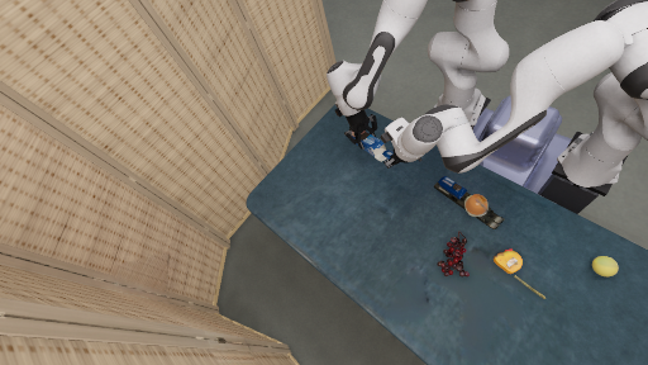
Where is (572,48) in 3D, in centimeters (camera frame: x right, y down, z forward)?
(47.8, -25.7, 63.0)

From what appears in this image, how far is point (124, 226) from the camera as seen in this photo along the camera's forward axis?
1.35 meters

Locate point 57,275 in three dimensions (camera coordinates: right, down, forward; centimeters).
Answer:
(-85.2, 29.7, 104.7)

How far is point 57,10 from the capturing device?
97.2 centimetres

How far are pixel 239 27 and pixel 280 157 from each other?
90.3cm

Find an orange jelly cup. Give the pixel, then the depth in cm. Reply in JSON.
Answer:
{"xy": [472, 202], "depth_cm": 114.0}

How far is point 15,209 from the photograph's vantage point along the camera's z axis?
37.99 inches

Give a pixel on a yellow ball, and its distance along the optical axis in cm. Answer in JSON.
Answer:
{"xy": [600, 266], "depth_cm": 98.1}

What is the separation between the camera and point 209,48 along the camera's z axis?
150.1 cm

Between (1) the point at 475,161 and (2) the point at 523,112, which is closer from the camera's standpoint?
(2) the point at 523,112

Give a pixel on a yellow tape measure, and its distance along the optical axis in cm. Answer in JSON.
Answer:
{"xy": [513, 264], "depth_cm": 105.6}

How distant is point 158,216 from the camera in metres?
1.54

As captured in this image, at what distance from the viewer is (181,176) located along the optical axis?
162.0cm

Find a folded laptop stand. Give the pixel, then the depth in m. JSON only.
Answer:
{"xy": [492, 223], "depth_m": 1.151}

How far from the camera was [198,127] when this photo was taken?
1.56 metres

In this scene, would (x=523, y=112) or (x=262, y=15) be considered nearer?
(x=523, y=112)

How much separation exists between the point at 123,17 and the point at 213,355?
3.783ft

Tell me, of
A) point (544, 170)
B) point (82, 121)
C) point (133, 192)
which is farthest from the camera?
point (544, 170)

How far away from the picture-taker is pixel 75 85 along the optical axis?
3.592ft

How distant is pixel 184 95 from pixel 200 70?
141 mm

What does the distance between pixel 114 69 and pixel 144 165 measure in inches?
16.82
